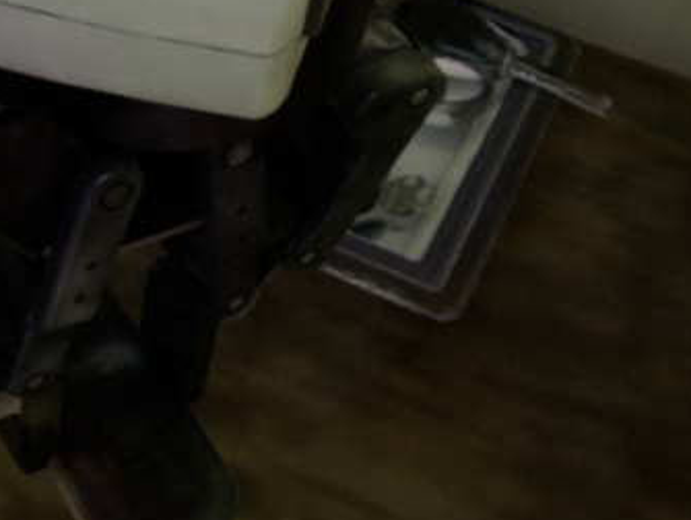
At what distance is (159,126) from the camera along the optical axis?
187 millimetres

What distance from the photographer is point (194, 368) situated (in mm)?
300

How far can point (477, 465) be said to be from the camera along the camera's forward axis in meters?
0.392

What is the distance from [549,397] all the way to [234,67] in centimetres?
32.1

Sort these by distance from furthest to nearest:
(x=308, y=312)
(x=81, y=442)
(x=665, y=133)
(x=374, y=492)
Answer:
(x=665, y=133) > (x=308, y=312) > (x=374, y=492) > (x=81, y=442)

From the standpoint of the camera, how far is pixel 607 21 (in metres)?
0.543

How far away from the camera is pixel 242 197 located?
24.4cm

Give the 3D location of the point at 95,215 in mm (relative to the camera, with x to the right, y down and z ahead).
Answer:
(-43, -8, 221)

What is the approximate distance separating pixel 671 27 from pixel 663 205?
92 mm

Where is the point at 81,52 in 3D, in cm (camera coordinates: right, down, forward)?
(-2.3, -1.8, 10.9)

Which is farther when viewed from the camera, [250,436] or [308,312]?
[308,312]

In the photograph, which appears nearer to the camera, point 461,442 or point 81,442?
point 81,442

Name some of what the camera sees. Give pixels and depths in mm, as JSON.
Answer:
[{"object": "dark elongated rounded gadget", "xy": [114, 488], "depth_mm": 285}]

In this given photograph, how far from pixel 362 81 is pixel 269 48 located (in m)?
0.148

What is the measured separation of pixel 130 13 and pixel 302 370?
0.992ft

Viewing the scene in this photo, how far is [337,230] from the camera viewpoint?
284 mm

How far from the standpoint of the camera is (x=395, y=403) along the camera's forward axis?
401 millimetres

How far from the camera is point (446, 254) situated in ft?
1.353
